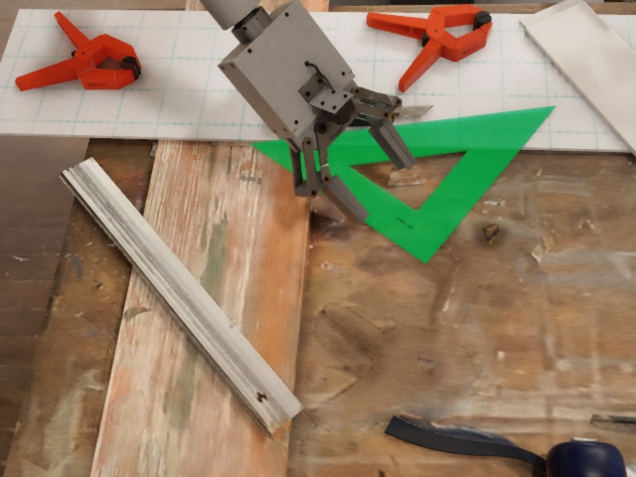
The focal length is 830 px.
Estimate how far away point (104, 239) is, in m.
0.917
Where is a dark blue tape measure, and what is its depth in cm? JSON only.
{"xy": [562, 464], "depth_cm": 70.2}
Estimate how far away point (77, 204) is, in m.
0.944
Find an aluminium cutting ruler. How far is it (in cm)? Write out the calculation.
Location: (82, 177)
Edges: (165, 305), (195, 279)
Apparent size = √((195 − 165)² + (305 − 279)²) = 40 px
Actual size ≈ 4.1 cm
Distance = focal length × actual size ÷ apparent size = 830 × 4.1 ÷ 40 = 85.1 cm
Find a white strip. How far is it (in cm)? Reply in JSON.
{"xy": [583, 46], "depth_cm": 96.5}
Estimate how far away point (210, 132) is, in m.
0.956
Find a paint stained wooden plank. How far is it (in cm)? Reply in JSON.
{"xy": [246, 252], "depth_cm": 88.0}
